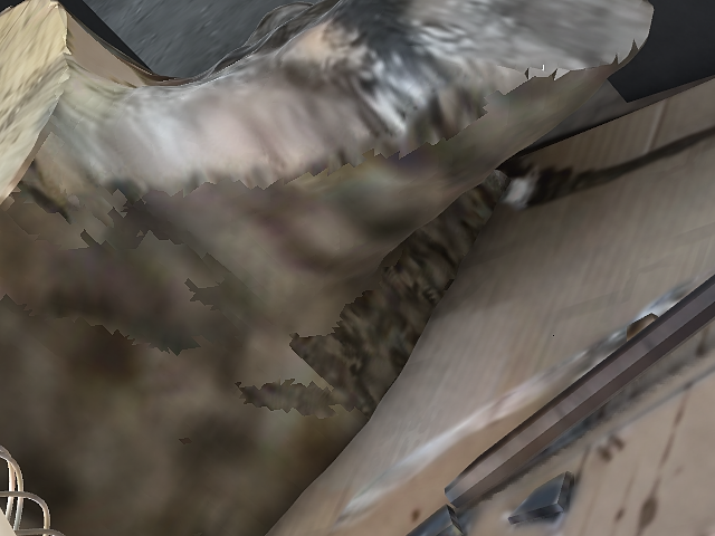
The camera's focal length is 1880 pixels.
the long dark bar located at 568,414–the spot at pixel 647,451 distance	0.046 m
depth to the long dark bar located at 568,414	0.833 m
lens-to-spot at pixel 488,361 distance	0.948 m
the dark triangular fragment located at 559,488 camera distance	0.818 m
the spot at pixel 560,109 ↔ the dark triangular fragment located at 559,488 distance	0.176 m
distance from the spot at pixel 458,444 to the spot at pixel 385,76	0.184 m
